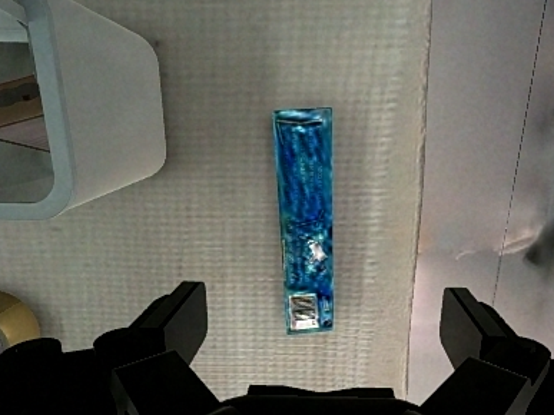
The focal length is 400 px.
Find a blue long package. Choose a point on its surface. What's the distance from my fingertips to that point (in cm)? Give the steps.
Where the fingertips would meet: at (324, 302), depth ≈ 15.3 cm
Blue long package: at (304, 226), depth ≈ 36.8 cm
Forward = object depth - fingertip depth = 36.8 - 15.3 = 21.5 cm
Right of the fingertips ≈ -2.0 cm
Down from the fingertips ≈ -3.6 cm
Total distance = √(forward² + right² + down²) = √(21.5² + (-2.0)² + (-3.6)²) = 21.9 cm
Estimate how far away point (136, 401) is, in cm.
7.1
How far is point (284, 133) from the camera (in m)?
0.345
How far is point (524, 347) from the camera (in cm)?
9.8
